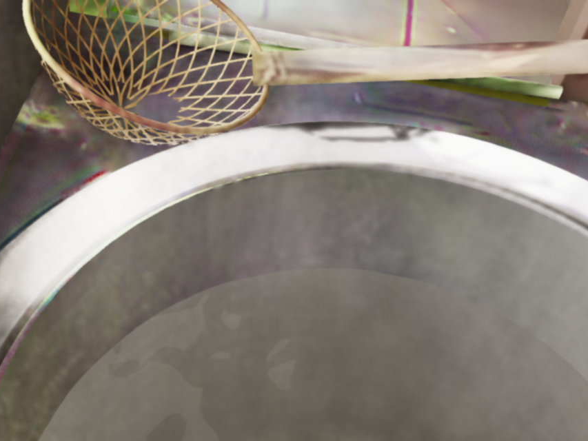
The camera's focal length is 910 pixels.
At what distance from the camera does the spot at column 470, row 244 appear? Tell me briefly. Estimated at 51.7 centimetres.
How much is the distance from the spot at column 553, row 65 to the wire strainer located at column 412, row 65? Tell me briefly. ~7.5 centimetres
the camera and the spot at column 318, row 245 less than 80 centimetres apart? (yes/no) yes
